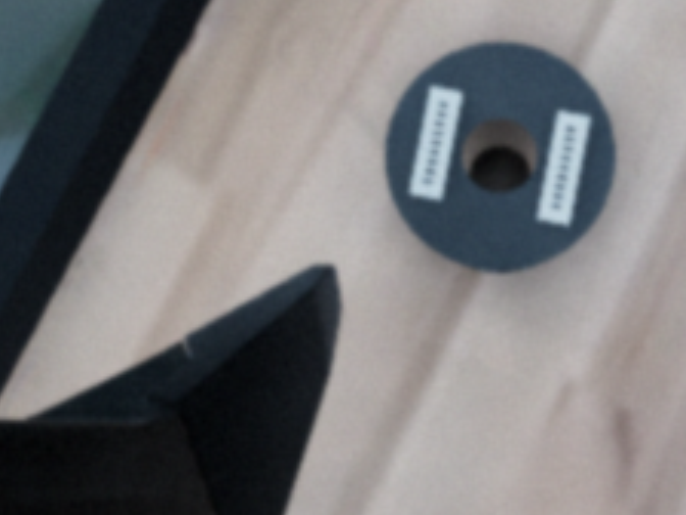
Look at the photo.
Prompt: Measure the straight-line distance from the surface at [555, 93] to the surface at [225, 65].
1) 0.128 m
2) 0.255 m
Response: 1

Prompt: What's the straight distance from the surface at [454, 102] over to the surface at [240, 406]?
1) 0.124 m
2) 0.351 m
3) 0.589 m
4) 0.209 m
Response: 1

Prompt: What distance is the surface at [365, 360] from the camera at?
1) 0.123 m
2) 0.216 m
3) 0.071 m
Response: 2

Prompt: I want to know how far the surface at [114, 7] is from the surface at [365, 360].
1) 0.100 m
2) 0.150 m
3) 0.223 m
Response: 2

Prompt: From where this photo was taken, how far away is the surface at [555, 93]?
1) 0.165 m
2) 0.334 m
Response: 1

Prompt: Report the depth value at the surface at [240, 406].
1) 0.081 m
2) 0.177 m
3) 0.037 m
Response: 1

